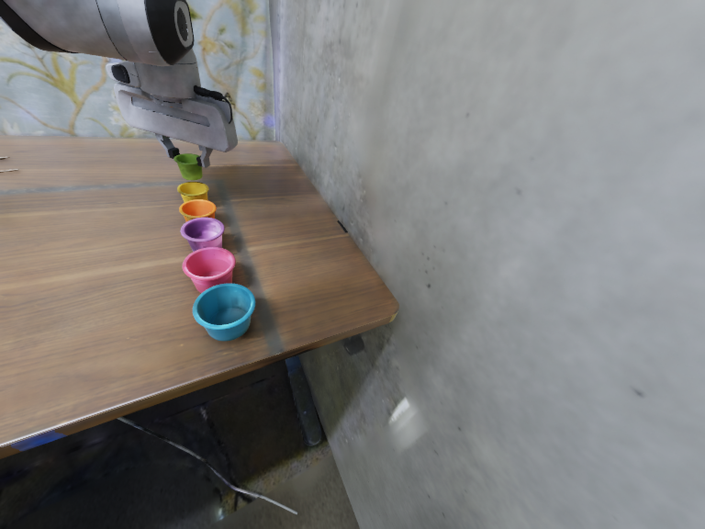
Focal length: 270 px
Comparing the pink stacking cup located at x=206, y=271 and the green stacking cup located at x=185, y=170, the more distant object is the green stacking cup.
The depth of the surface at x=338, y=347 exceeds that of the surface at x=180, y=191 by 25.0 centimeters.
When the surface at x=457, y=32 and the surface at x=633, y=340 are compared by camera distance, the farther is the surface at x=457, y=32.
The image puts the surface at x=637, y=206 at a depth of 19.4 centimeters.
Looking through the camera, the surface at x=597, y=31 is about 19.7 centimeters away.
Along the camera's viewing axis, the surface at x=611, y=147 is 20.0 centimeters out.
